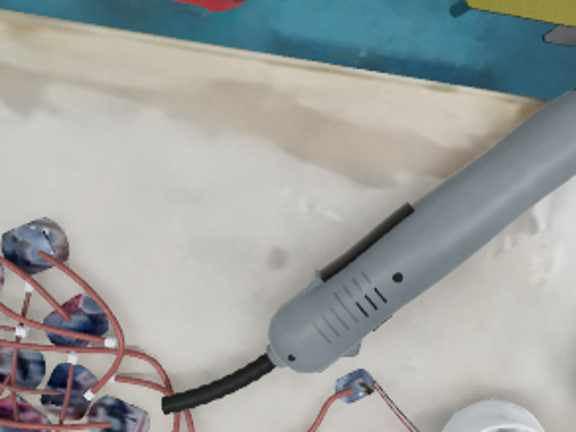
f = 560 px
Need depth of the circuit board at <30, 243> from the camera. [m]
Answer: 0.269 m
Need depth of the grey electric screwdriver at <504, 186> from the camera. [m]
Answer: 0.222 m
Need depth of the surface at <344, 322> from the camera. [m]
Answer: 0.237 m
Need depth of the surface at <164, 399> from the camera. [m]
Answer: 0.265 m
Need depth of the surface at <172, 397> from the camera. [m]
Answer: 0.264 m
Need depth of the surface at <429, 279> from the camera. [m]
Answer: 0.233 m
